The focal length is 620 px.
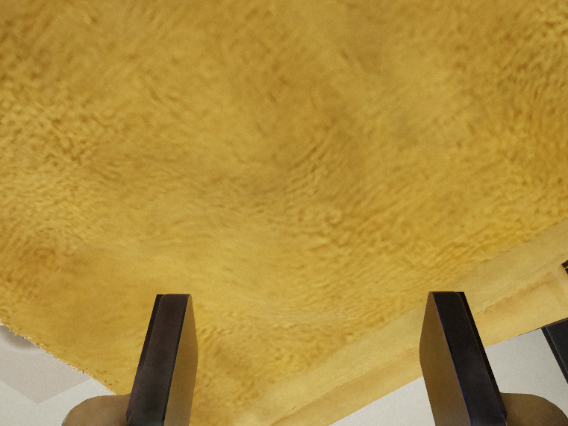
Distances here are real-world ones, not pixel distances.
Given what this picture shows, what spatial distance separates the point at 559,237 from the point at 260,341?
0.094 m

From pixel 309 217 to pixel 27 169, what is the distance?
0.221ft

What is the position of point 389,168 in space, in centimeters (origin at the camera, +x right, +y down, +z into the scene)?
(2.6, -1.1, 15.2)

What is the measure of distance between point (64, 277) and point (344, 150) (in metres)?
0.085

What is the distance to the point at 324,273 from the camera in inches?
6.51

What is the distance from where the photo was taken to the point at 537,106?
5.86 inches

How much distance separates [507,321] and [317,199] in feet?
0.298

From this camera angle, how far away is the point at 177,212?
0.159 meters

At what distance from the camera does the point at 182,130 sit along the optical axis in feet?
0.448

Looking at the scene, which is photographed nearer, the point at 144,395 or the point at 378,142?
the point at 144,395

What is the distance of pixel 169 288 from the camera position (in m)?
0.184

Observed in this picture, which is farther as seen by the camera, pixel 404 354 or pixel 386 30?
pixel 404 354

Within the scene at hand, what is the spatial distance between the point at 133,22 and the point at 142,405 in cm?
7.3

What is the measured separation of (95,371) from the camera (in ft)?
0.627

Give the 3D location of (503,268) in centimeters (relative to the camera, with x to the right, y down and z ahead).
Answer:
(6.2, 1.6, 17.5)

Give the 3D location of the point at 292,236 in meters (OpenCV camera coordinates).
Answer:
(0.002, 0.006, 0.158)

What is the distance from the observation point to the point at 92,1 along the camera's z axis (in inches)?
4.78

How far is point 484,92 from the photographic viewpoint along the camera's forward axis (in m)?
0.144

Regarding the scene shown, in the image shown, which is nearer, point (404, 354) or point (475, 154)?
point (475, 154)

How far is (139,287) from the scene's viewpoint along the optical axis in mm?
181

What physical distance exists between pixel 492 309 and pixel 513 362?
1.293 m

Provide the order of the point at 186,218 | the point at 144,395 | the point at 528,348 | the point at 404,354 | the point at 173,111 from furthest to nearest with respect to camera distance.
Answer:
the point at 528,348 → the point at 404,354 → the point at 186,218 → the point at 173,111 → the point at 144,395

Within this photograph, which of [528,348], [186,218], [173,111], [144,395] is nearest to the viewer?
[144,395]
